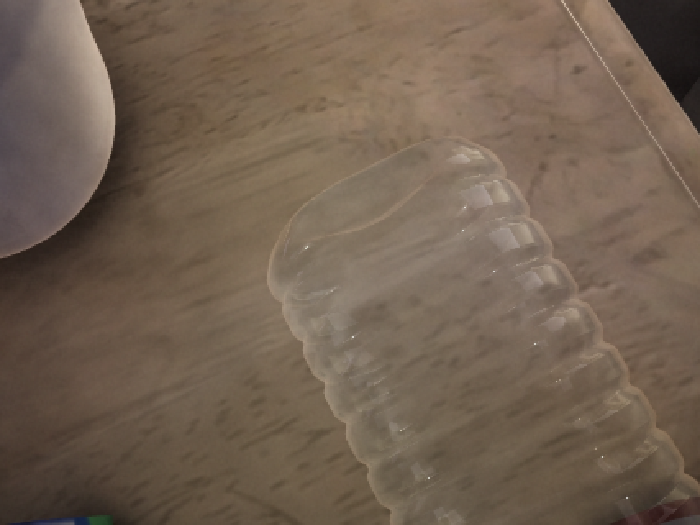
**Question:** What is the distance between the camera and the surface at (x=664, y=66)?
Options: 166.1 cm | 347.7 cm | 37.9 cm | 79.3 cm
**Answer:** 79.3 cm

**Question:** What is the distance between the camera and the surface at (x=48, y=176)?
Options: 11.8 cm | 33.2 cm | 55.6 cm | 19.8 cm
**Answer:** 19.8 cm

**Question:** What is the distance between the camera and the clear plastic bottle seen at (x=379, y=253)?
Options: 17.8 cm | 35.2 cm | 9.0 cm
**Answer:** 17.8 cm

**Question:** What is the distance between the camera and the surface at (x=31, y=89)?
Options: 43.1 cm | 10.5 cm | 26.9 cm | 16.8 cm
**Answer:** 16.8 cm

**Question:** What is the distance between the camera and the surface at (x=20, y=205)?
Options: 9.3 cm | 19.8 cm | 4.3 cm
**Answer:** 19.8 cm

